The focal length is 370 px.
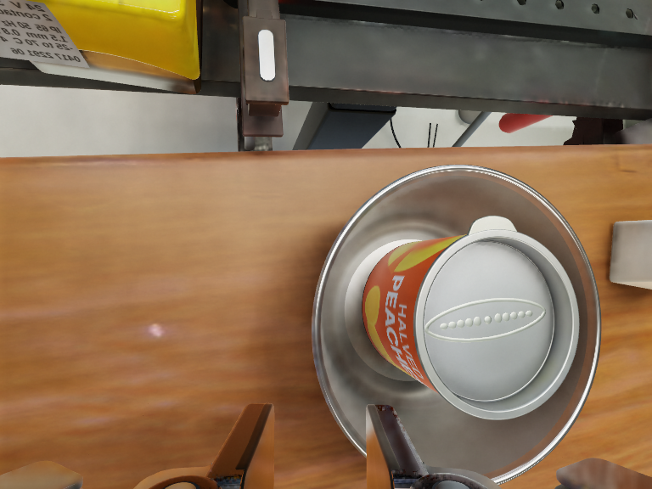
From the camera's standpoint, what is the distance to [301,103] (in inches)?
40.01

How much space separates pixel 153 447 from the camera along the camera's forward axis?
0.515ft

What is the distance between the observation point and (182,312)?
6.40 inches

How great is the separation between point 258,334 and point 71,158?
4.30 inches

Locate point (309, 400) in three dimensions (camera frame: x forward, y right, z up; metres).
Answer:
(0.173, -0.008, -0.072)

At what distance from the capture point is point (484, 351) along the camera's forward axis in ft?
0.448

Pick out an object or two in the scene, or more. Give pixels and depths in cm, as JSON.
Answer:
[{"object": "clamp", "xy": [267, 82], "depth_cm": 13.9}]

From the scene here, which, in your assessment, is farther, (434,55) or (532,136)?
(532,136)

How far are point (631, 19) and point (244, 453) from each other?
30.6 centimetres

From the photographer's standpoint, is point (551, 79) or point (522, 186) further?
point (551, 79)

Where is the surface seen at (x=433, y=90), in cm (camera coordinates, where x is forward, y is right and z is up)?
(20.5, 5.9, 8.4)

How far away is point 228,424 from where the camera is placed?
16.4cm

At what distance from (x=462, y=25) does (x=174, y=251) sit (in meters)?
0.193

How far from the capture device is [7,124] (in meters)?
0.855

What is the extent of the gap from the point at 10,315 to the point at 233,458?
0.452 ft

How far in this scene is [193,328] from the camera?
0.163 metres

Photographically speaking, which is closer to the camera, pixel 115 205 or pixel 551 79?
pixel 115 205

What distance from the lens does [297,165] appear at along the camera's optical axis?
0.584ft
